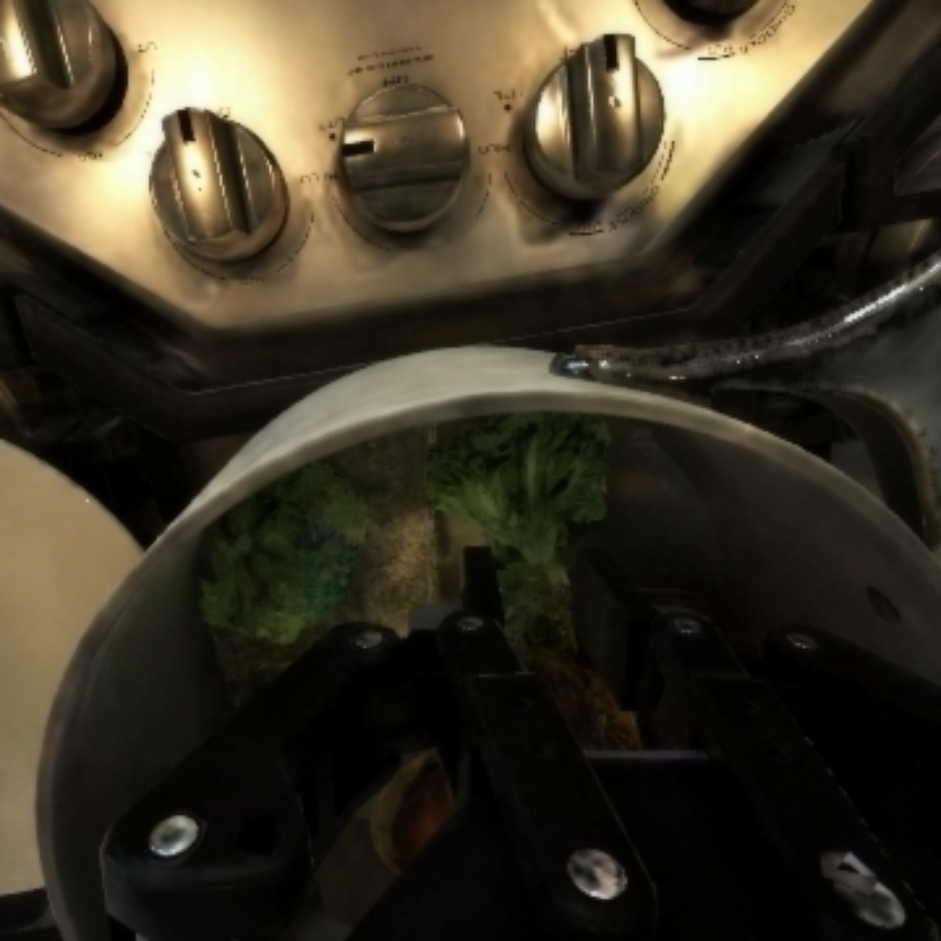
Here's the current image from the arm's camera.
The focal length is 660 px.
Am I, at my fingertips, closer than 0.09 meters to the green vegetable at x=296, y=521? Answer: yes
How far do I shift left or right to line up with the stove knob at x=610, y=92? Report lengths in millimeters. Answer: right by 26 millimeters
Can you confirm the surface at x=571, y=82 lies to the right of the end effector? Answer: yes
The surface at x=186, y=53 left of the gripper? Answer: yes
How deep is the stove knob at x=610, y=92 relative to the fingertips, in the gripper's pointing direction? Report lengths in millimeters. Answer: 60 millimeters
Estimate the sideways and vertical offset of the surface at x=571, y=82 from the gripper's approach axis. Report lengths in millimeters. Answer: right by 18 millimeters and up by 130 millimeters
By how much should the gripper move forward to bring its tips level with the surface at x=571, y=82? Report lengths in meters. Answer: 0.074 meters
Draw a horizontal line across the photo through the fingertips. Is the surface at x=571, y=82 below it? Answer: no
